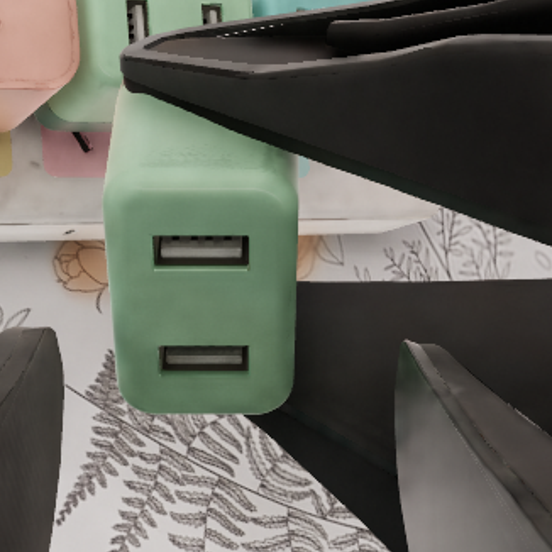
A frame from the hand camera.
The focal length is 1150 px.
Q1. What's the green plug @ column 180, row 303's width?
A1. approx. 2.5 cm

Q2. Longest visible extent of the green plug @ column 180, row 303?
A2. approx. 4.2 cm

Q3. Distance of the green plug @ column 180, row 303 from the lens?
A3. approx. 15.5 cm

